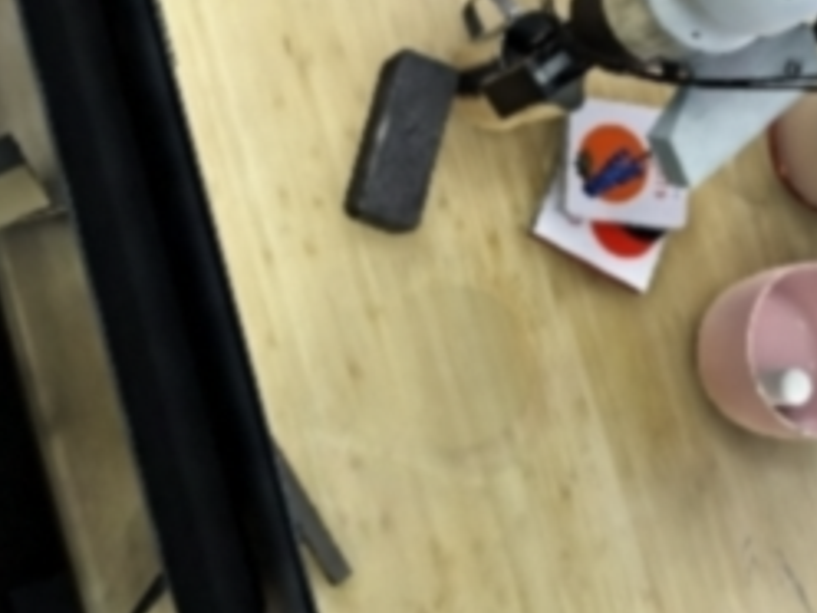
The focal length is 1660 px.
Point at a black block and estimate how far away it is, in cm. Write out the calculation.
Position in the image: (393, 130)
Opposite edges: (377, 230), (424, 55)
Size in pixels = √((424 - 377)² + (230 - 55)²) = 181 px
Actual size ≈ 13.0 cm
Depth = focal length · actual size / size in pixels = 1660 · 13.0 / 181 = 119.2 cm
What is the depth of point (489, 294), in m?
1.210
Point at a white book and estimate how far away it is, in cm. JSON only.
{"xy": [597, 245], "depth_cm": 123.0}
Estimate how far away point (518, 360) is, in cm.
120.9
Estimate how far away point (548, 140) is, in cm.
124.8
